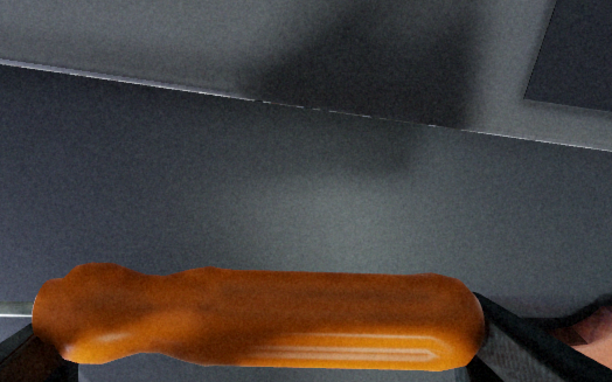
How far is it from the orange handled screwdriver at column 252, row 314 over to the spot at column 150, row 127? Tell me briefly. 75 mm
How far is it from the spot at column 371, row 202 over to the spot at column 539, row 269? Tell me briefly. 69 mm
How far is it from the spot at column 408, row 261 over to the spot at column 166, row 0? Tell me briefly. 113 mm
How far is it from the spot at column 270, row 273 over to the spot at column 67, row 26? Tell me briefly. 71 mm
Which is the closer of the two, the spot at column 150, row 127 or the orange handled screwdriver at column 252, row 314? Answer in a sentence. The orange handled screwdriver at column 252, row 314 is nearer.
